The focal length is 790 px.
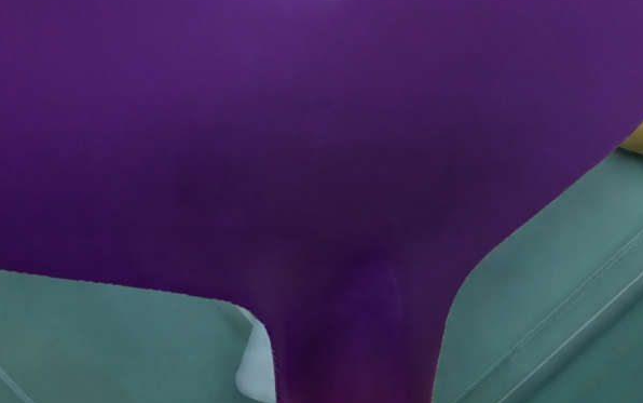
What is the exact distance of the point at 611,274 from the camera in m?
0.306

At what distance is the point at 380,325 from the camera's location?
7.2cm

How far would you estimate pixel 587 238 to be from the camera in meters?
0.305

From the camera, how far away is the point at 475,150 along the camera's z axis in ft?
0.218

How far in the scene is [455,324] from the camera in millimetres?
313

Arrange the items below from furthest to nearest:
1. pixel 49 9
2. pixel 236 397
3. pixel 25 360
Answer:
pixel 236 397 > pixel 25 360 > pixel 49 9

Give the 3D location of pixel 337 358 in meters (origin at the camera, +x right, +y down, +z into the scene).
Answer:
(0.002, 0.015, 0.077)

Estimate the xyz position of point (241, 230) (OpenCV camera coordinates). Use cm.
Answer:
(-0.6, 0.2, 6.2)

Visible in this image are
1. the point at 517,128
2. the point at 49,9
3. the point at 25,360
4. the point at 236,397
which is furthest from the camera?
the point at 236,397

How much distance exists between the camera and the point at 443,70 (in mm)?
62

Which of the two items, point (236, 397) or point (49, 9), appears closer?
point (49, 9)

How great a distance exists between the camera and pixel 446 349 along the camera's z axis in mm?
314

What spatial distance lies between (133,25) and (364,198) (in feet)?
0.082

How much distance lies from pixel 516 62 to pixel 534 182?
0.040 feet

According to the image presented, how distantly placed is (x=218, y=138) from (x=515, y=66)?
2.5cm

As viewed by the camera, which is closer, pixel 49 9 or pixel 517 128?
pixel 49 9

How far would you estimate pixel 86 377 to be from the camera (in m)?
0.218

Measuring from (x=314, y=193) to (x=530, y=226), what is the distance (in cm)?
25.9

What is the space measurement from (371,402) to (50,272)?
0.036 m

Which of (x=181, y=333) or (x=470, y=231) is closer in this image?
(x=470, y=231)

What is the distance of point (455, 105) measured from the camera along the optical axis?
6.4 centimetres

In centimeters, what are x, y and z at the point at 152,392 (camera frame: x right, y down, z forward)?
(-5.1, 5.8, 23.7)
